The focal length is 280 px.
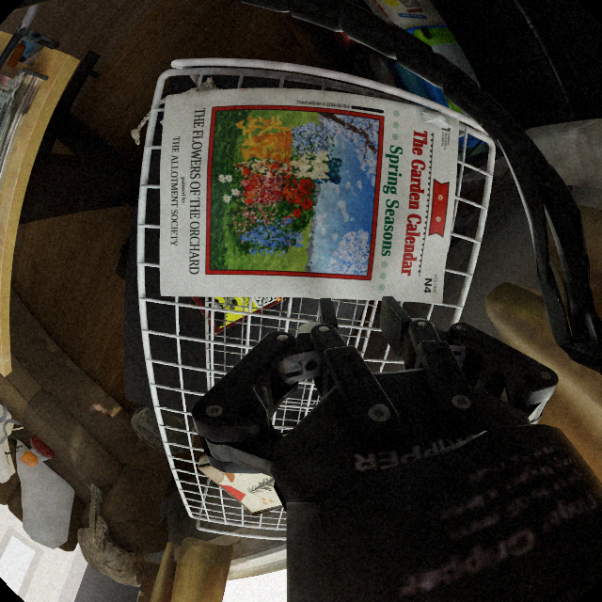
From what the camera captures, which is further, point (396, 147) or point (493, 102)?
point (396, 147)

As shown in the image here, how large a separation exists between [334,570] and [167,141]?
0.198 m

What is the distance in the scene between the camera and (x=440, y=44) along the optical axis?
409mm

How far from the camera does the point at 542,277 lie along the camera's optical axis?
0.151 ft

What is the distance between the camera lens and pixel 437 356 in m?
0.090

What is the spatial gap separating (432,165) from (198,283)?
0.167m

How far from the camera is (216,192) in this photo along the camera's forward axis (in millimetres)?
155

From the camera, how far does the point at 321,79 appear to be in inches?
5.56

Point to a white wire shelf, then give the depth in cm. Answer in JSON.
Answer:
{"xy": [181, 65], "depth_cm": 11.8}

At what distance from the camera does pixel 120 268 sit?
0.930 meters

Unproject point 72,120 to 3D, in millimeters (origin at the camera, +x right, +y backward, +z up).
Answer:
(-913, -696, 721)

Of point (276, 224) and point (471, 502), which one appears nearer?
point (471, 502)

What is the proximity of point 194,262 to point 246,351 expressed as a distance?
0.076 m

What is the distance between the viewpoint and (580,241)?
0.042 metres

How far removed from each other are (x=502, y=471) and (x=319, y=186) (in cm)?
16.0

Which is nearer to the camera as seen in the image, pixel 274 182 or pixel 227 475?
pixel 274 182

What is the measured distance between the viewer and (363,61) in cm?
68.5

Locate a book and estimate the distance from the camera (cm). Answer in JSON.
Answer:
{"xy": [322, 191], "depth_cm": 15.9}

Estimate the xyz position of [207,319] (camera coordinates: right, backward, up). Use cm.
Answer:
(-14.0, -40.6, -2.7)
